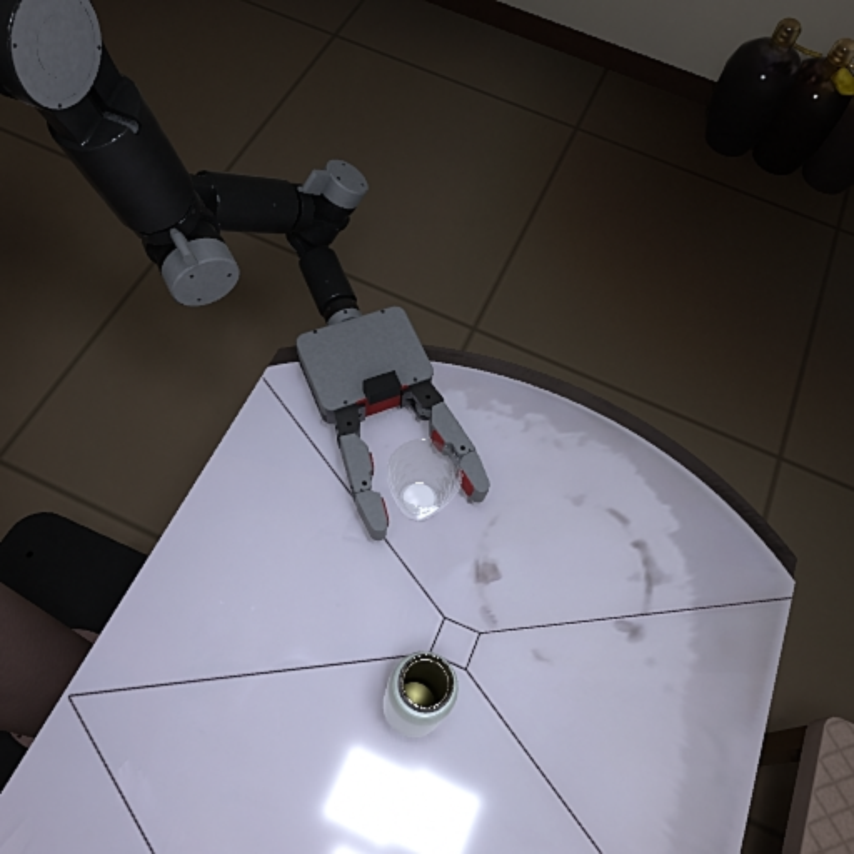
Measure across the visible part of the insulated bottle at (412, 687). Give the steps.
Real size ≈ 6.2 cm
Edges: (393, 668), (443, 718)
Size in pixels = √((443 − 393)² + (718 − 668)²) = 71 px
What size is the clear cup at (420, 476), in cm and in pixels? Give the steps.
Real size ≈ 8.8 cm
Edges: (392, 496), (455, 454)
Size in pixels = √((455 − 392)² + (496 − 454)²) = 76 px
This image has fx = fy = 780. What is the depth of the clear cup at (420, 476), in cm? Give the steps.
Depth = focal length × real size / size in pixels = 780 × 8.8 / 76 = 90.3 cm
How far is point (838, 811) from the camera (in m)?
1.092
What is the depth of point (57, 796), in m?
0.767
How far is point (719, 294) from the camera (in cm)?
207.1
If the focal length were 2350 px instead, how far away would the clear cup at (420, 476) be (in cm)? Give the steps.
Depth = focal length × real size / size in pixels = 2350 × 8.8 / 76 = 272.1 cm
